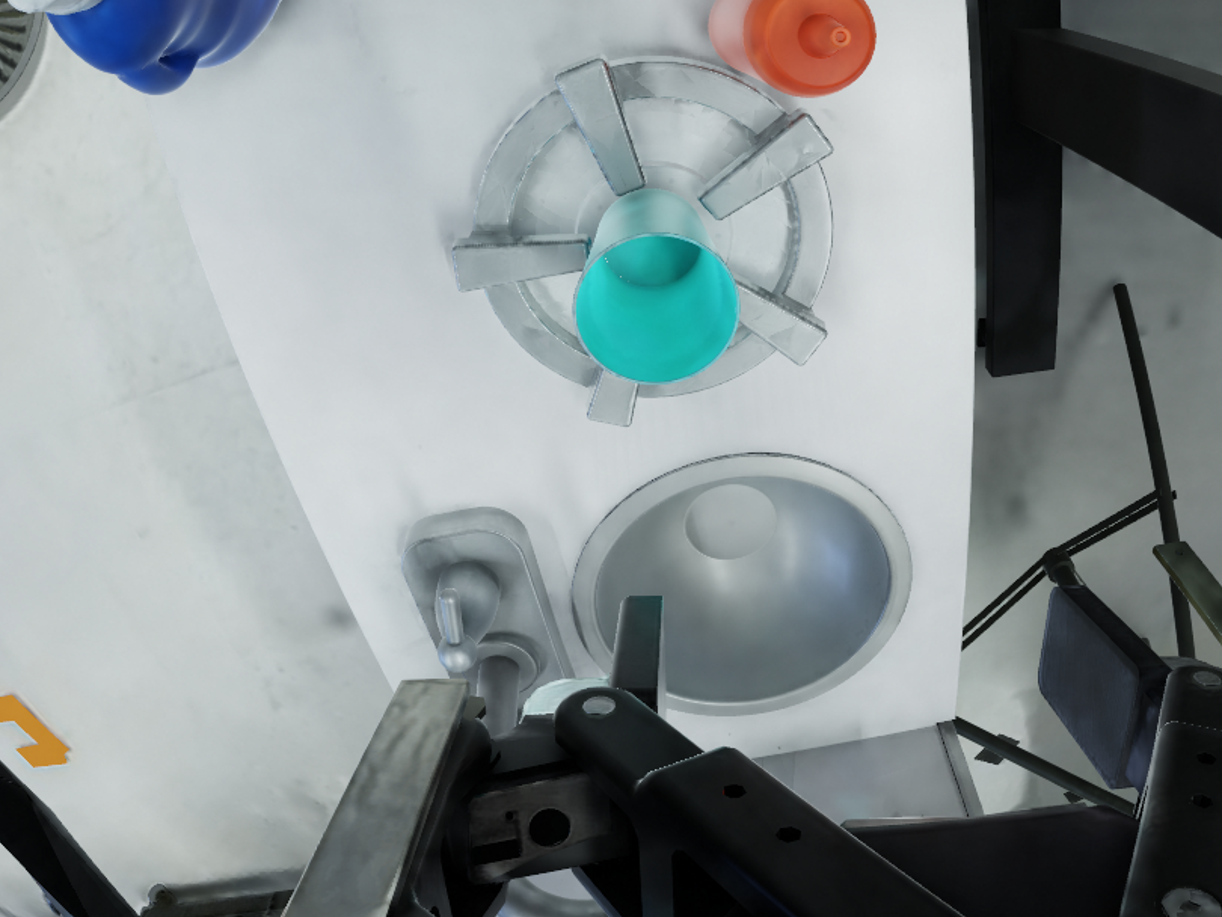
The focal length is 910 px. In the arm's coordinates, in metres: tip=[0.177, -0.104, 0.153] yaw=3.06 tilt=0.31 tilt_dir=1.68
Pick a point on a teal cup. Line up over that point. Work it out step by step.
Teal cup: pixel (635, 272)
Going straight down, the gripper lands at: (732, 257)
Offset right in the image ≈ -0.036 m
Offset up in the image ≈ -0.001 m
Image right, in the arm's axes = (cos(yaw), sin(yaw)) = (cos(3.06), sin(3.06)) = (-0.997, 0.082)
Image up, in the arm's axes = (-sin(yaw), cos(yaw)) = (-0.082, -0.997)
Move = offset right × image right + offset up × image up = -0.036 × (-0.997, 0.082) + (-0.001) × (-0.082, -0.997) = (0.036, -0.002) m
Goal = tip + move = (0.177, -0.104) + (0.036, -0.002) = (0.213, -0.106) m
Distance to move = √(0.036² + (-0.002)²) = 0.036 m
Already lined up (within 0.02 m)? 0.036 ≥ 0.02, so no
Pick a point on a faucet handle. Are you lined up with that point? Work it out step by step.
Faucet handle: pixel (465, 585)
Going straight down, the gripper lands at: (732, 257)
Offset right in the image ≈ -0.114 m
Offset up in the image ≈ -0.129 m
Image right, in the arm's axes = (cos(yaw), sin(yaw)) = (cos(3.06), sin(3.06)) = (-0.997, 0.082)
Image up, in the arm's axes = (-sin(yaw), cos(yaw)) = (-0.082, -0.997)
Move = offset right × image right + offset up × image up = -0.114 × (-0.997, 0.082) + (-0.129) × (-0.082, -0.997) = (0.124, 0.119) m
Goal = tip + move = (0.177, -0.104) + (0.124, 0.119) = (0.301, 0.015) m
Distance to move = √(0.124² + 0.119²) = 0.172 m
Lined up (within 0.02 m)? 0.172 ≥ 0.02, so no
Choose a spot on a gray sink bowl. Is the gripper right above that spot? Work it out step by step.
Gray sink bowl: pixel (718, 542)
Going straight down, the gripper lands at: (732, 257)
Offset right in the image ≈ 0.003 m
Offset up in the image ≈ -0.184 m
Image right, in the arm's axes = (cos(yaw), sin(yaw)) = (cos(3.06), sin(3.06)) = (-0.997, 0.082)
Image up, in the arm's axes = (-sin(yaw), cos(yaw)) = (-0.082, -0.997)
Move = offset right × image right + offset up × image up = 0.003 × (-0.997, 0.082) + (-0.184) × (-0.082, -0.997) = (0.012, 0.184) m
Goal = tip + move = (0.177, -0.104) + (0.012, 0.184) = (0.189, 0.080) m
Distance to move = √(0.012² + 0.184²) = 0.184 m
Lined up (within 0.02 m)? 0.184 ≥ 0.02, so no
